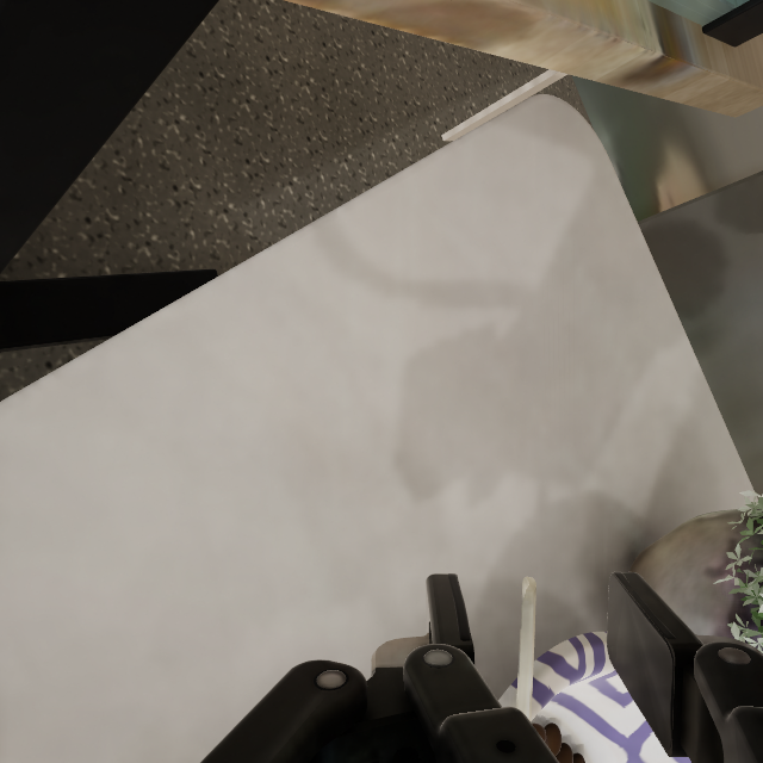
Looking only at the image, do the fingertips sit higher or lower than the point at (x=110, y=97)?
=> lower
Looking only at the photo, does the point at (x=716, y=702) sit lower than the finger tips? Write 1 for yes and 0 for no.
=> 1
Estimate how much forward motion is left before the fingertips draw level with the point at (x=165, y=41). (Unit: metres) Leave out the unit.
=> 0.155
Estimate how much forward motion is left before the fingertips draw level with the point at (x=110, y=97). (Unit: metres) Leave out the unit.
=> 0.188
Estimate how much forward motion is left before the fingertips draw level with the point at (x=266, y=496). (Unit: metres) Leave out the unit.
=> 0.012
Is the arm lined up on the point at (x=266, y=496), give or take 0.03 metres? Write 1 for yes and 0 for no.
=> 0
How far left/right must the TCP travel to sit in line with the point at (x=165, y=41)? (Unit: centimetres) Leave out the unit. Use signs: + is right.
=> -13.1
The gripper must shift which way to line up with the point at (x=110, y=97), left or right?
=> left
